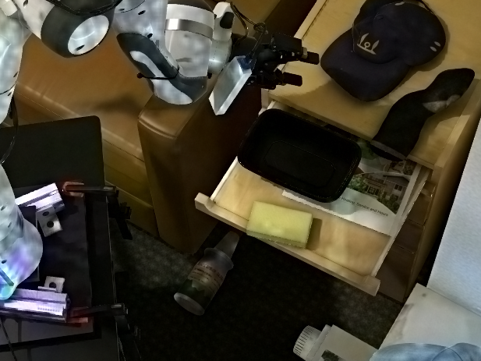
nearest pick (the black tray seen at (296,168), the spray bottle): The black tray
the black tray seen at (296,168) longest dimension: 0.7 feet
the dark navy cap seen at (376,34) depth estimate: 6.8 feet
the open wooden drawer seen at (365,249) / the dark navy cap seen at (376,34) distance: 1.4 feet
